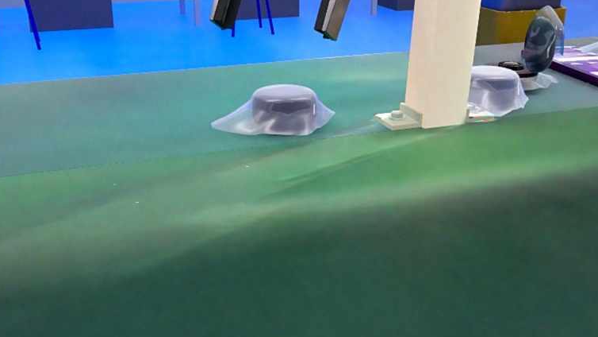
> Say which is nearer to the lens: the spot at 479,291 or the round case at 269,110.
spot at 479,291
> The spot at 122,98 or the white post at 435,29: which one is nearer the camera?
white post at 435,29
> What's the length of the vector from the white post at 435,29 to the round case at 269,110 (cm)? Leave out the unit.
15.3
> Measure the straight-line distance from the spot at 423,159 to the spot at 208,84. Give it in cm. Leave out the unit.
29.9
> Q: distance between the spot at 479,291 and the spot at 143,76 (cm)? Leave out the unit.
53.1
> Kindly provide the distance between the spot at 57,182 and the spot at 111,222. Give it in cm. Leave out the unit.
8.5
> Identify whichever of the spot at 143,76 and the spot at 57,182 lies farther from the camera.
spot at 143,76
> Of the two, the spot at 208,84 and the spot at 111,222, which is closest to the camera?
spot at 111,222
